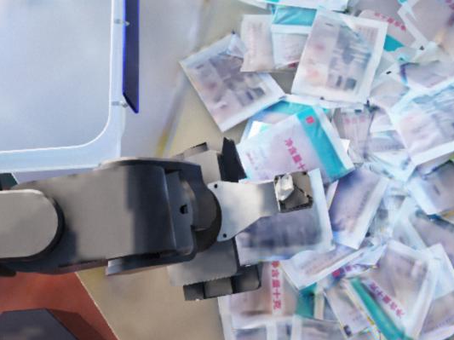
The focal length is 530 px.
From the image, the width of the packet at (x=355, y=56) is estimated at 8.3 cm.
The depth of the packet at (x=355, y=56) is 57.7 cm.
